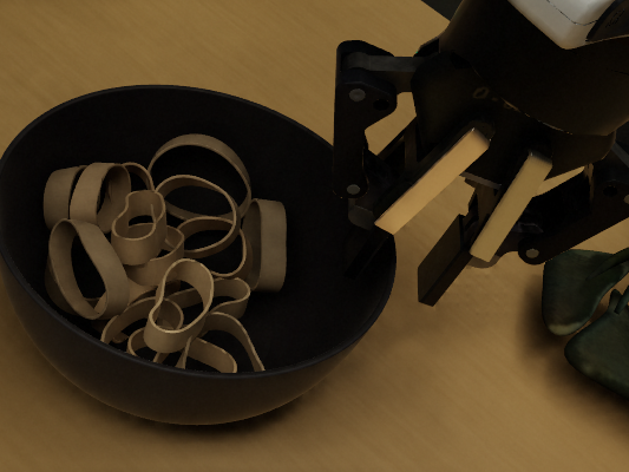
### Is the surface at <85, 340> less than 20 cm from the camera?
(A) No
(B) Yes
A

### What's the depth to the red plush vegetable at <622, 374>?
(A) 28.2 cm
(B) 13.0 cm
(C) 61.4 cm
C

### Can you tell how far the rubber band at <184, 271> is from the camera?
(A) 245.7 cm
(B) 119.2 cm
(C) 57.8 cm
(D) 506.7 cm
C

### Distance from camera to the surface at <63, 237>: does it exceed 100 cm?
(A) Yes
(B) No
B

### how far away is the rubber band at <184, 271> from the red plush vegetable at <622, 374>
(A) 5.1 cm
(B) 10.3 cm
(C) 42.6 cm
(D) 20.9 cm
D

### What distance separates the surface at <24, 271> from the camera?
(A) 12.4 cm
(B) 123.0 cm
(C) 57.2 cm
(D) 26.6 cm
C

